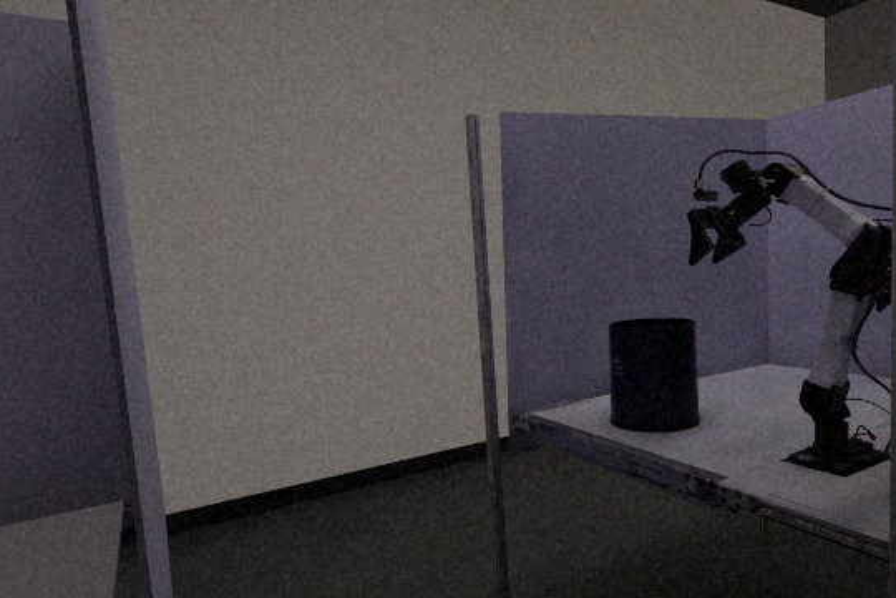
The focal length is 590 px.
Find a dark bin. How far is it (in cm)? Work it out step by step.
Position in the image: (647, 384)
Edges: (610, 376), (696, 374)
Apparent size = √((696 - 610)² + (376 - 374)²) = 86 px
True size ≈ 21.3 cm
Depth = focal length × true size / apparent size = 590 × 21.3 / 86 = 146.1 cm
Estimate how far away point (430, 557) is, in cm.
248.9
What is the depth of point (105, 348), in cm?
121.3
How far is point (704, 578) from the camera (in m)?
2.196
